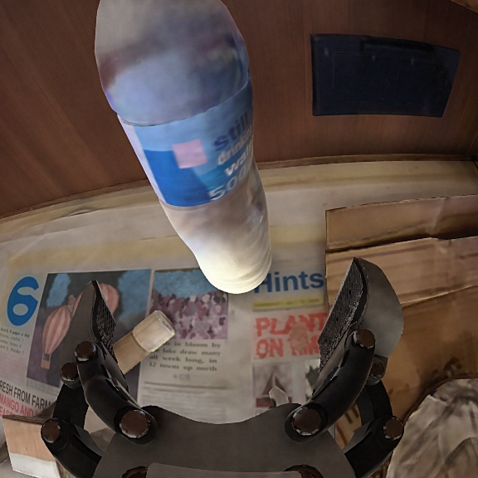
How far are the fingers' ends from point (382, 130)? ~23.3 cm
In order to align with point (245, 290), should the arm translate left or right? right
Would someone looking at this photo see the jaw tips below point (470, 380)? no
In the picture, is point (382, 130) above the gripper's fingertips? yes
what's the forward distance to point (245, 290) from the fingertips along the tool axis ~3.9 cm
